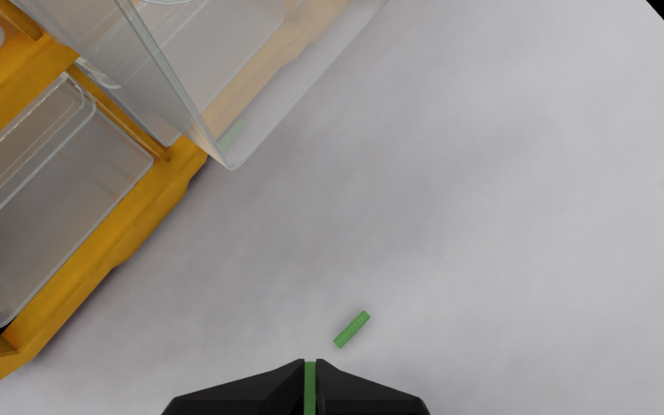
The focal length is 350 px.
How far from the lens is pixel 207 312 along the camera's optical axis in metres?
0.198

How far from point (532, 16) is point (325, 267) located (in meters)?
0.238

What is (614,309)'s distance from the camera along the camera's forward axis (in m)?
0.205

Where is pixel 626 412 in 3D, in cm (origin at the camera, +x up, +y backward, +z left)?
(-11.1, -19.0, -15.9)

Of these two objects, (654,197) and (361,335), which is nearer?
(361,335)

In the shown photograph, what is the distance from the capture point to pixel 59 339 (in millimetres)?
191

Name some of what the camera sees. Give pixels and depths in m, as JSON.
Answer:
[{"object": "green wall plug", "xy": [361, 320], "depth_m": 0.193}]

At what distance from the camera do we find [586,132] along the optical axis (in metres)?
0.236

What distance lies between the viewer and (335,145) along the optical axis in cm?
22.8

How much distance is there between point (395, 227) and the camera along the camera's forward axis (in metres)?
0.215

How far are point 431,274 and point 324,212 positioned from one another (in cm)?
7.4

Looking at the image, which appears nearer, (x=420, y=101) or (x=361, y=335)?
(x=361, y=335)

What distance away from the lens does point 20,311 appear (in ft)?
0.569

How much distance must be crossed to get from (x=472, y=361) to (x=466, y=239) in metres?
0.070

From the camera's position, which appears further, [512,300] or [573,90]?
[573,90]

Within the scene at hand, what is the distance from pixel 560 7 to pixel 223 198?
280mm

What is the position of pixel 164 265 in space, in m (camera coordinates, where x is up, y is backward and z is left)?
(-0.035, -0.204, 0.100)

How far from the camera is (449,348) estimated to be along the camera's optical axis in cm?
19.7
